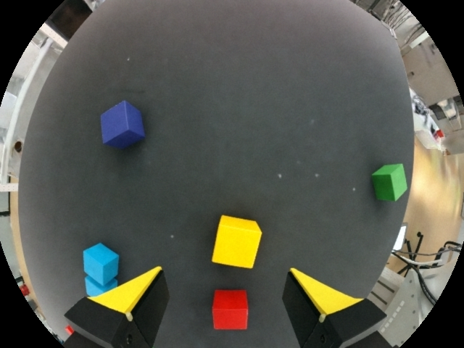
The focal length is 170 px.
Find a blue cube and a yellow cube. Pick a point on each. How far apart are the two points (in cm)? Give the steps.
Blue cube: pixel (99, 256), depth ≈ 11.7 cm
Yellow cube: pixel (233, 246), depth ≈ 10.8 cm
Difference in the image plane ≈ 14.0 cm
Depth difference = 11.7 - 10.8 = 0.9 cm
Straight-line distance = √(difference in the image plane² + depth difference²) = √(14.0² + 0.9²) = 14.0 cm
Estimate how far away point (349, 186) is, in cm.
13.9
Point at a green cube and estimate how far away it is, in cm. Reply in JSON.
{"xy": [392, 187], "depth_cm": 10.9}
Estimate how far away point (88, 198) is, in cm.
13.9
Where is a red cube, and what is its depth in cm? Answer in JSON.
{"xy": [234, 306], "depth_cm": 11.1}
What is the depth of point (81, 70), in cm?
14.4
